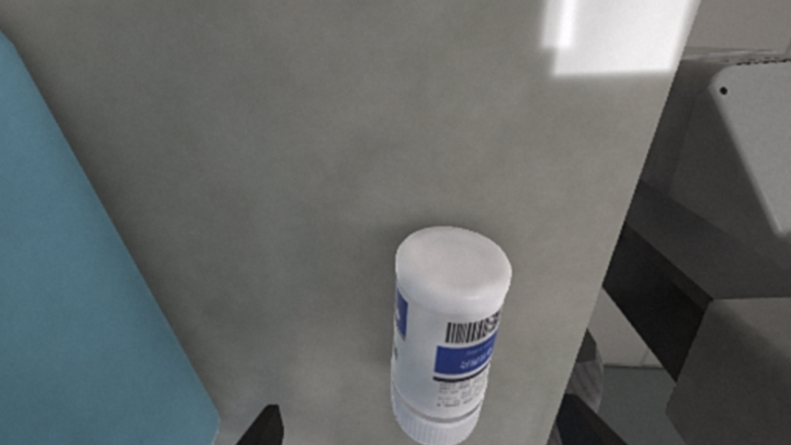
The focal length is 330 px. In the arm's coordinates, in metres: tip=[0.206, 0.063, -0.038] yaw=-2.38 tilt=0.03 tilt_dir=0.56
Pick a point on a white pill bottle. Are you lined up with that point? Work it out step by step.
White pill bottle: pixel (441, 323)
Where the gripper would land: (417, 336)
Gap right in the picture ≈ 0.008 m
Gap up in the picture ≈ 0.011 m
Picture right, in the arm's axes = (cos(yaw), sin(yaw)) = (cos(-2.38), sin(-2.38)) = (-0.724, -0.690)
Picture up, in the arm's axes = (-sin(yaw), cos(yaw)) = (0.690, -0.724)
Move = gap right · picture right + gap up · picture up = 0.008 · (-0.724, -0.690) + 0.011 · (0.690, -0.724) = (0.002, -0.013) m
Goal = tip + move = (0.206, 0.063) + (0.002, -0.013) = (0.208, 0.050) m
Distance to move = √(0.002² + (-0.013)²) = 0.013 m
Lined up (within 0.02 m)? 0.013 < 0.02, so yes
